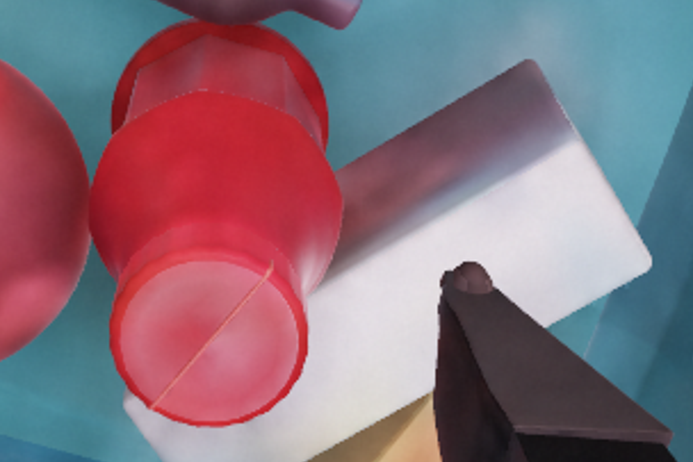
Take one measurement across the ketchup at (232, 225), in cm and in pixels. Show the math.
Actual size ~ 2.9 cm
Edges: (91, 190), (334, 251)
Apparent size = sqrt((334 - 91)**2 + (251 - 190)**2) = 251 px
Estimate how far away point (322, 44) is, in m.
0.24
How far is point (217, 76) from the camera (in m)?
0.22
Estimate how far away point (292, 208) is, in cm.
19.3
